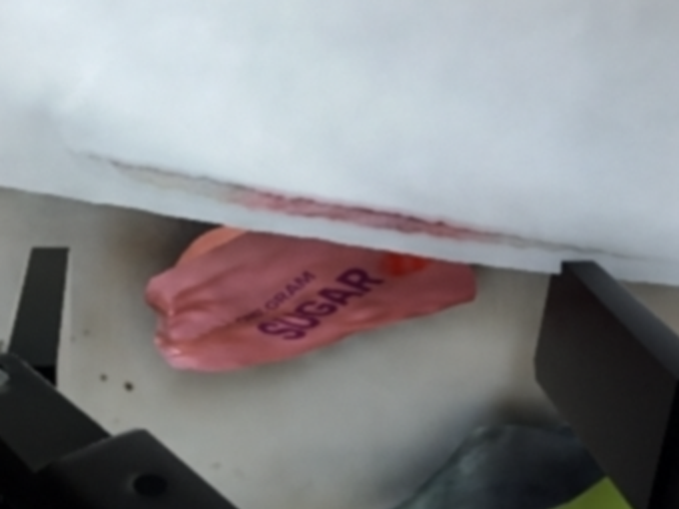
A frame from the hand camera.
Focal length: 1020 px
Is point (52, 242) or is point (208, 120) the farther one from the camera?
Point (52, 242)
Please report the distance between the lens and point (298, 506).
21.4 cm
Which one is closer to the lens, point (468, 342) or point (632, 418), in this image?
Point (632, 418)
